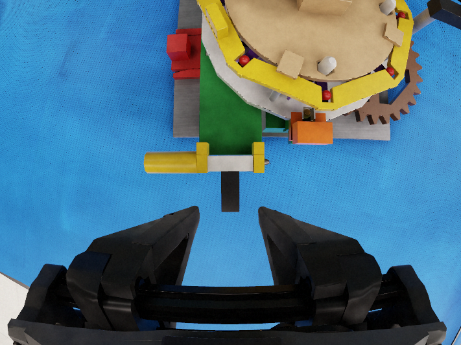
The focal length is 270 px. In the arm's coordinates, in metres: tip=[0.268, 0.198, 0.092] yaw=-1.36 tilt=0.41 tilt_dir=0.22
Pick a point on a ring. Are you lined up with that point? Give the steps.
Ring: at (397, 57)
Going straight down, the gripper lands at: (229, 209)
Gap right in the picture ≈ 0.106 m
Gap up in the picture ≈ 0.101 m
Picture right, in the arm's axes = (cos(yaw), sin(yaw)) = (cos(-1.36), sin(-1.36)) = (0.209, -0.978)
Picture up, in the arm's axes = (-sin(yaw), cos(yaw)) = (0.978, 0.209)
Move = gap right · picture right + gap up · picture up = 0.106 · (0.209, -0.978) + 0.101 · (0.978, 0.209) = (0.121, -0.083) m
Target = tip + move = (0.268, 0.198) + (0.121, -0.083) = (0.389, 0.115) m
Length of the move = √(0.121² + (-0.083)²) = 0.147 m
Lined up (within 0.02 m)? 0.147 ≥ 0.02, so no
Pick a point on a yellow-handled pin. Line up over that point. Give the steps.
Yellow-handled pin: at (180, 161)
Going straight down, the gripper lands at: (229, 209)
Gap right in the picture ≈ -0.032 m
Gap up in the picture ≈ 0.031 m
Picture right, in the arm's axes = (cos(yaw), sin(yaw)) = (cos(-1.36), sin(-1.36)) = (0.209, -0.978)
Picture up, in the arm's axes = (-sin(yaw), cos(yaw)) = (0.978, 0.209)
Move = gap right · picture right + gap up · picture up = -0.032 · (0.209, -0.978) + 0.031 · (0.978, 0.209) = (0.024, 0.038) m
Target = tip + move = (0.268, 0.198) + (0.024, 0.038) = (0.292, 0.236) m
Length of the move = √(0.024² + 0.038²) = 0.045 m
Lined up before moving (within 0.02 m)? 0.045 ≥ 0.02, so no
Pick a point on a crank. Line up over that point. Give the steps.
Crank: at (437, 6)
Going straight down, the gripper lands at: (229, 209)
Gap right in the picture ≈ 0.131 m
Gap up in the picture ≈ 0.136 m
Picture right, in the arm's axes = (cos(yaw), sin(yaw)) = (cos(-1.36), sin(-1.36)) = (0.209, -0.978)
Picture up, in the arm's axes = (-sin(yaw), cos(yaw)) = (0.978, 0.209)
Move = gap right · picture right + gap up · picture up = 0.131 · (0.209, -0.978) + 0.136 · (0.978, 0.209) = (0.160, -0.100) m
Target = tip + move = (0.268, 0.198) + (0.160, -0.100) = (0.428, 0.098) m
Length of the move = √(0.160² + (-0.100)²) = 0.189 m
Lined up before moving (within 0.02 m)? 0.189 ≥ 0.02, so no
